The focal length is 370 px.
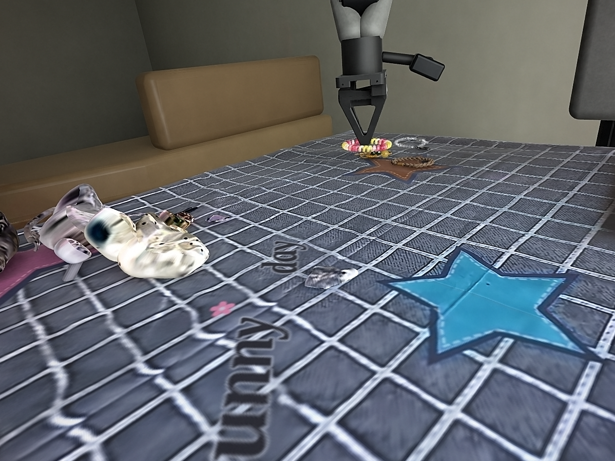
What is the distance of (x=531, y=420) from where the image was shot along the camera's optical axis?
17.4 cm

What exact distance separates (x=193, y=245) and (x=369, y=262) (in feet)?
0.53

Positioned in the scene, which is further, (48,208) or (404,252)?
(48,208)

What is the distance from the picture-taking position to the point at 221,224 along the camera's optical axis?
0.43m

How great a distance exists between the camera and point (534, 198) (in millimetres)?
406

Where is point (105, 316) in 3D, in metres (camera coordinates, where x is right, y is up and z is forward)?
(-0.155, -0.066, 0.286)

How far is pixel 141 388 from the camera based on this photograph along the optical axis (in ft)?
0.71

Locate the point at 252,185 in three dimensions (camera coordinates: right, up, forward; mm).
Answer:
(-83, 69, 565)

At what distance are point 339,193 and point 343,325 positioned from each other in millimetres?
266

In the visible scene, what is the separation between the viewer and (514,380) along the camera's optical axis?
0.19m

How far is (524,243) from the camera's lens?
0.32m

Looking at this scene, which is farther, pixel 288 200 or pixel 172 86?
pixel 172 86

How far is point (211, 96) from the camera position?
7.593ft

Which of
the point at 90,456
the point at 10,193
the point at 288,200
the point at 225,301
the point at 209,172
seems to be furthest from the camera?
the point at 10,193

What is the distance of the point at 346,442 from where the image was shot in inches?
6.76

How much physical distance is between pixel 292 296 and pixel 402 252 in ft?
0.36

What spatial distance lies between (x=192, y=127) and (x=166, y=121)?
6.50 inches
